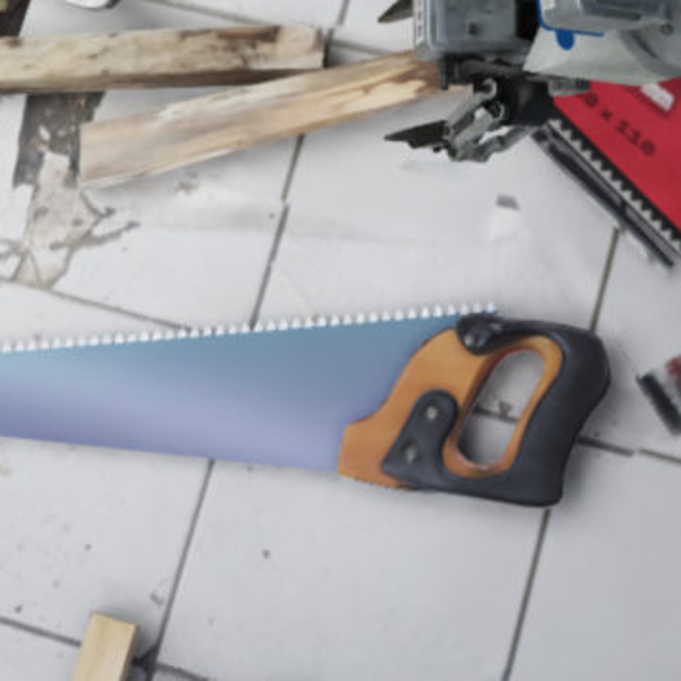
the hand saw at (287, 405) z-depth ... 39in
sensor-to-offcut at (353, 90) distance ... 39in
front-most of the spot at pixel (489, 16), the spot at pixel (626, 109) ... the spot at pixel (489, 16)
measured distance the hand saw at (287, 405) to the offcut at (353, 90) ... 8in
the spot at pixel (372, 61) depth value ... 39in
